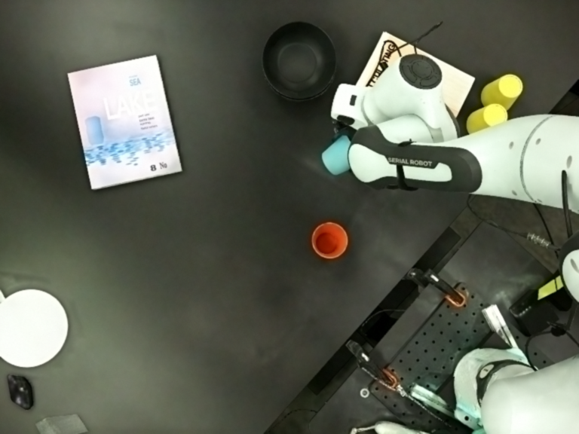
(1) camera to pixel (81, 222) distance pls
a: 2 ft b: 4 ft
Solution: b
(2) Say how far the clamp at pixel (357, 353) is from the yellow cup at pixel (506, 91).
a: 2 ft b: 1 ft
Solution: a
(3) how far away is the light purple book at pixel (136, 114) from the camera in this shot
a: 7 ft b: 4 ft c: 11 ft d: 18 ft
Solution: b
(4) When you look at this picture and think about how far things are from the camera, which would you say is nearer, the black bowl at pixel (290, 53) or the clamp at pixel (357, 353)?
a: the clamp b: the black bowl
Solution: a
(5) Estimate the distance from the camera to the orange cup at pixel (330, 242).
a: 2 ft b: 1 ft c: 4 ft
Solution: c
